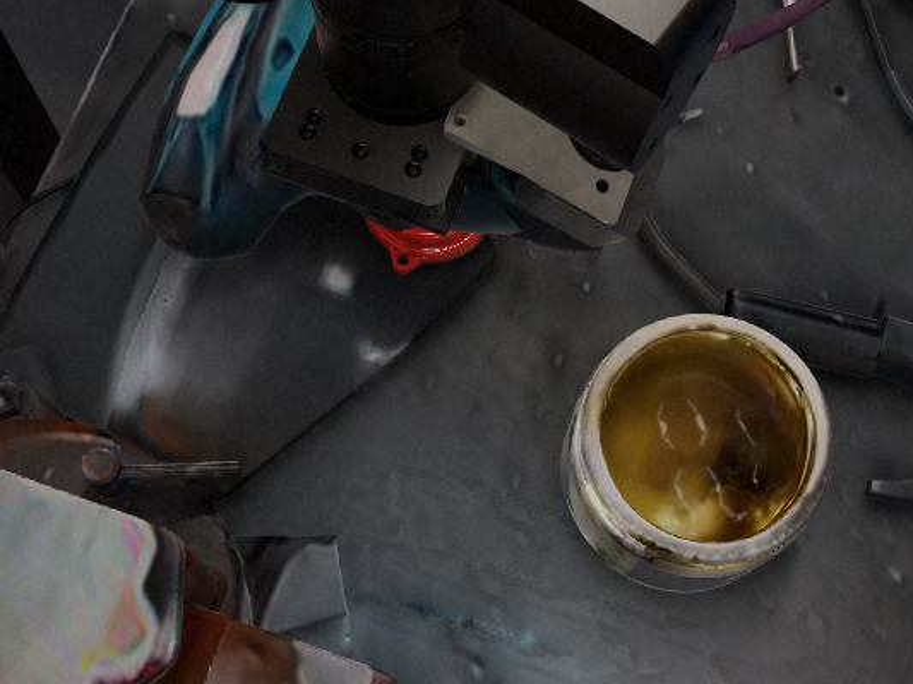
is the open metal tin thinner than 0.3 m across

yes

